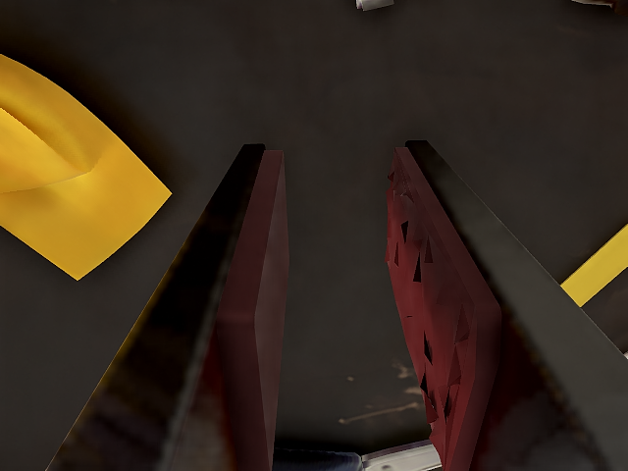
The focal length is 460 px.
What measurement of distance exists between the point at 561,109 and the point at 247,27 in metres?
0.076

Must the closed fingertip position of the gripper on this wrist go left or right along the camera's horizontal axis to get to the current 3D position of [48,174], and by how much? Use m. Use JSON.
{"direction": "left", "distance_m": 0.063}

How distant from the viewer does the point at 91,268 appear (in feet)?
0.392

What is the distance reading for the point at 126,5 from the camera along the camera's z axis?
97mm

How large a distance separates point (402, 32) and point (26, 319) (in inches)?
5.19

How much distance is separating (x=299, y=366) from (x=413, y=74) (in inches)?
3.73

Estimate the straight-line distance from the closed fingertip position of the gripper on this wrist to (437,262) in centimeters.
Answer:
3.3

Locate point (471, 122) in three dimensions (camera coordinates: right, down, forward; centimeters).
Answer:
(3.8, -2.7, 11.1)

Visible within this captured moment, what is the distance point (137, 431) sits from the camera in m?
0.026

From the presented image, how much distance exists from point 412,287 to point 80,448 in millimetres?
42

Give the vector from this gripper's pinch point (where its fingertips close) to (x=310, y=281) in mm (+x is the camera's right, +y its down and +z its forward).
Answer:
(-5, 18, 54)

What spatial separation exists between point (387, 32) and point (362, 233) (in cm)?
5.0

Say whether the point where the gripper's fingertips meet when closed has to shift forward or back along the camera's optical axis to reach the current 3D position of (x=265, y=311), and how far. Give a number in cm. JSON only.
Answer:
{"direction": "back", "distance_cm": 3.4}

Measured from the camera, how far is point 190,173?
116 mm

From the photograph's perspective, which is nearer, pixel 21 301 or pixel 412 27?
pixel 412 27

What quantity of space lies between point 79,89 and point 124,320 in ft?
0.222

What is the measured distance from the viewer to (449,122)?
111mm

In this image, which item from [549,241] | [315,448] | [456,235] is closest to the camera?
[456,235]

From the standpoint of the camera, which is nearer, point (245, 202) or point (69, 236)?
point (245, 202)

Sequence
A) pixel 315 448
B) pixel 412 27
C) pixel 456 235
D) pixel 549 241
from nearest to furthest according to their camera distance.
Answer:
pixel 456 235 → pixel 412 27 → pixel 549 241 → pixel 315 448

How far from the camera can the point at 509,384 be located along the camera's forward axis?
0.115 feet

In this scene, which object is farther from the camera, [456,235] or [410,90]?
[410,90]

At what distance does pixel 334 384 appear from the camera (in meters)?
0.153

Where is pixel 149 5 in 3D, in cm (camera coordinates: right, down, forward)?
(-3.5, -4.9, 9.7)

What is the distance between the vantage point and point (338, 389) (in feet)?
0.504

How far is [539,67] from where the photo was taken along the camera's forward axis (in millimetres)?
105

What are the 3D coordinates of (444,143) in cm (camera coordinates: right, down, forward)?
(3.2, -2.3, 11.3)
